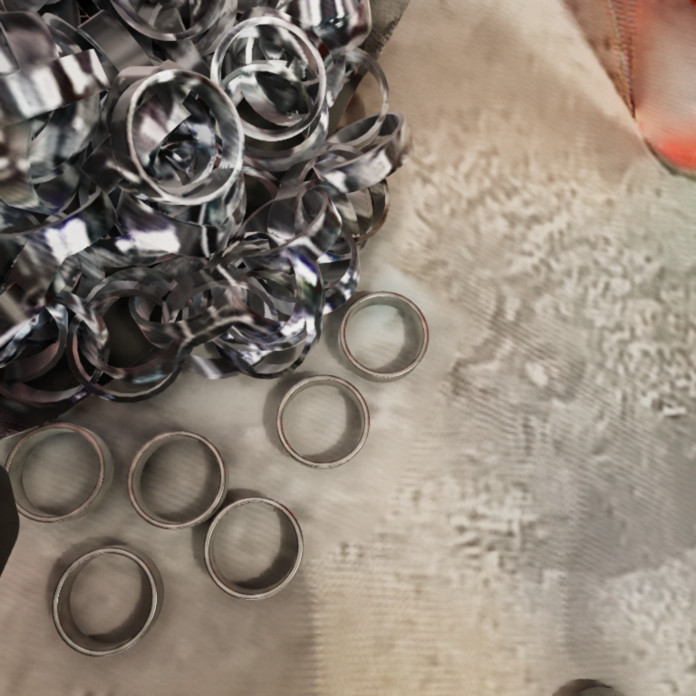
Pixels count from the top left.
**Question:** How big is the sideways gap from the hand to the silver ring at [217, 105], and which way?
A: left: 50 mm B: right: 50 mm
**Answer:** A: left: 50 mm

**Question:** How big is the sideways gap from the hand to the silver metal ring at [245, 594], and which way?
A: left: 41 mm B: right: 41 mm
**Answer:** A: left: 41 mm

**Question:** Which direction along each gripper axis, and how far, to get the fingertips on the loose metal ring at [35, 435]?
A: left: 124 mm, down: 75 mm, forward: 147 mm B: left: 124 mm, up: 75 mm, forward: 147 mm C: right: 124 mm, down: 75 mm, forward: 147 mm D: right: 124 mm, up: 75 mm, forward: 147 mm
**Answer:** A: left: 124 mm, down: 75 mm, forward: 147 mm

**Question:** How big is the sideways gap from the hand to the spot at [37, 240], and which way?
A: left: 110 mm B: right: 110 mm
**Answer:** A: left: 110 mm

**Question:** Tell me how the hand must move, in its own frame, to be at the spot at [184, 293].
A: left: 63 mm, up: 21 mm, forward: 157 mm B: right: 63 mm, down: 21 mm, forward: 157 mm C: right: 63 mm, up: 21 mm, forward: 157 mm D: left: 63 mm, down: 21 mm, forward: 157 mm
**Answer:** D: left: 63 mm, down: 21 mm, forward: 157 mm

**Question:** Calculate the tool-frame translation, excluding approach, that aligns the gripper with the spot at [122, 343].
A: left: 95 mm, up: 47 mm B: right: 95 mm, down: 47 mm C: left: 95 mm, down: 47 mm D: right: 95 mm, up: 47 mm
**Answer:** C: left: 95 mm, down: 47 mm

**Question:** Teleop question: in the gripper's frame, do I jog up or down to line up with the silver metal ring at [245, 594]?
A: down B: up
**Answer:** A: down

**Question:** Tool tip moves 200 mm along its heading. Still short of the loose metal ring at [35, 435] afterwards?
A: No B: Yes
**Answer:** A: No

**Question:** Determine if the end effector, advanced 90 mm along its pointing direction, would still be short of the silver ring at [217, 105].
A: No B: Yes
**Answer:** B: Yes

